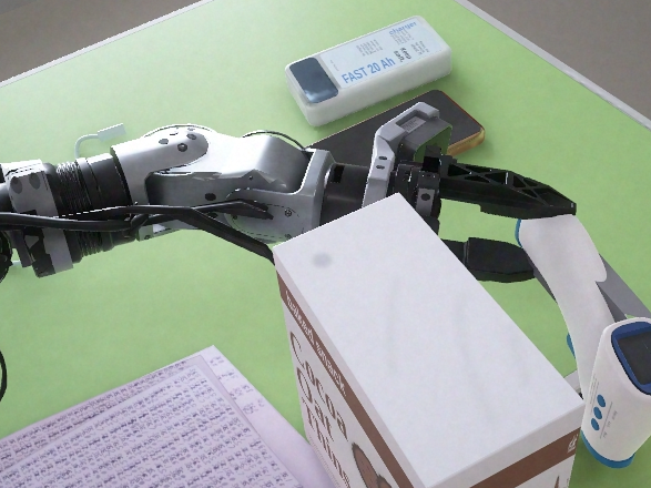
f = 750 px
Tell me the depth offset from the white box at (386, 323) to the white cord at (119, 128). Give it in m.
0.375m.
How far does point (451, 263) lie from the point of view of this shot (m)?
0.334m.
Distance from the white box at (386, 323) to the white cord at (119, 128) (m)?
0.454m.
From the camera's point of view, how much farther is the white power bank at (351, 69) than point (193, 430) (m)?
0.200m.
